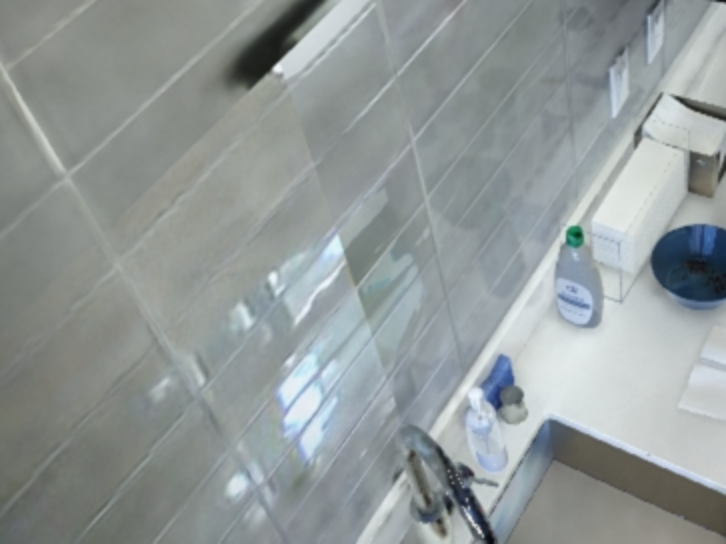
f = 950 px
[request] Could you estimate how far the metal napkin holder at (703,181) is from the camera? Answer in meters. A rough figure will do. Leave out the unit.
[reply] 1.8
[request] Work out whether the soap dispenser or the blue bowl at (703,241) is the more distant one.
[reply] blue bowl
[request] Pick the nearer of the large chrome faucet at (427,451) and the dish soap bottle at (571,301).
[reply] large chrome faucet
